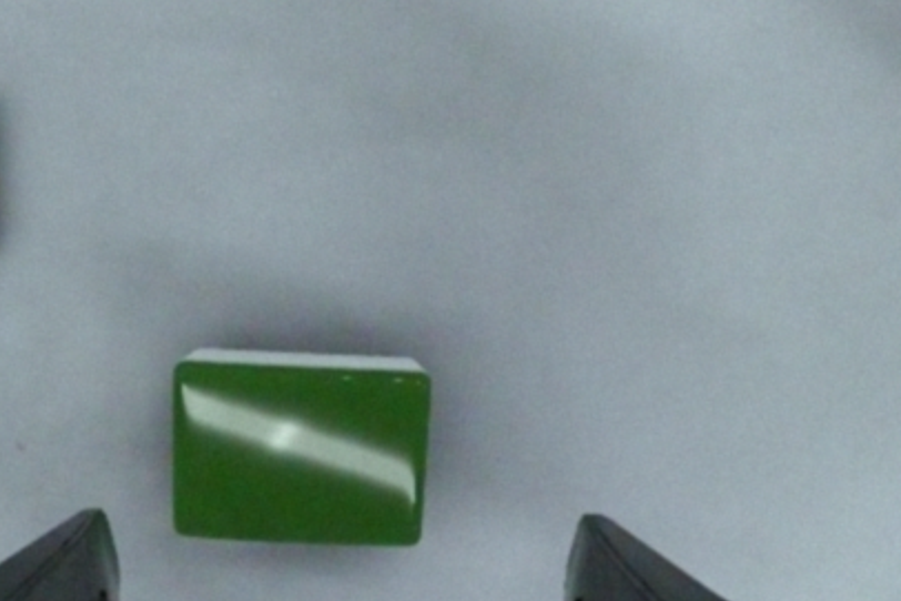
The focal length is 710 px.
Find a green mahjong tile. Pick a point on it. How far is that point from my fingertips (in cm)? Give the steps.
Where the fingertips would meet: at (337, 557), depth ≈ 9.6 cm
Green mahjong tile: at (256, 413), depth ≈ 13.7 cm
Ahead = object depth - fingertip depth = 13.7 - 9.6 = 4.1 cm
Right of the fingertips ≈ -1.7 cm
Down from the fingertips ≈ -1.5 cm
Total distance = √(ahead² + right² + down²) = √(4.1² + (-1.7)² + (-1.5)²) = 4.7 cm
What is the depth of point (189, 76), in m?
0.159
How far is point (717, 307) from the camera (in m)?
0.169
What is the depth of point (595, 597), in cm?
8.3
